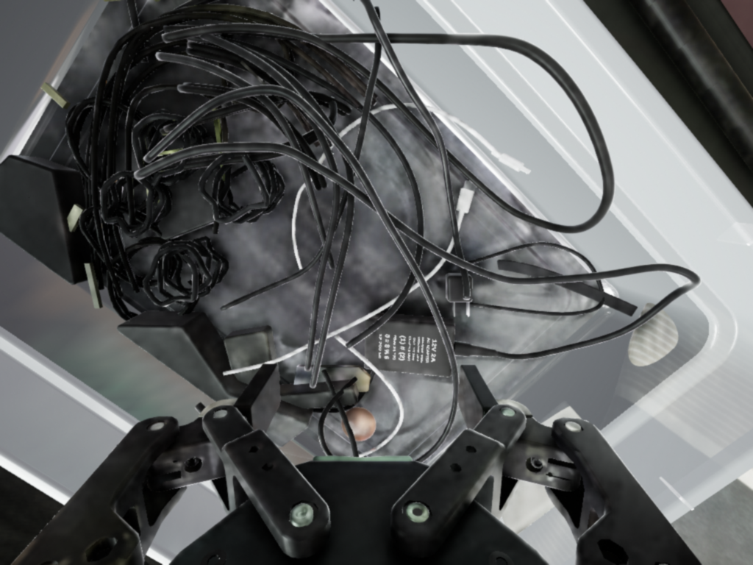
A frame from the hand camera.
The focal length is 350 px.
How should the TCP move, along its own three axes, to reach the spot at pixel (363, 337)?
Left 0.6 centimeters; down 2.3 centimeters; forward 9.6 centimeters
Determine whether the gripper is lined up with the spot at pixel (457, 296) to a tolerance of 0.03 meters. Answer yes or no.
No
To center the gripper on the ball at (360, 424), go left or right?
Left
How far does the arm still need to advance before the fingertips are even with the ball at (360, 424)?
11.9 centimeters
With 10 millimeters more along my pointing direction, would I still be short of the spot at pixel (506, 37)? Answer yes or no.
Yes
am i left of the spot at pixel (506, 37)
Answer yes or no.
Yes
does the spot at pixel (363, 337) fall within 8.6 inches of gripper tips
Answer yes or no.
Yes
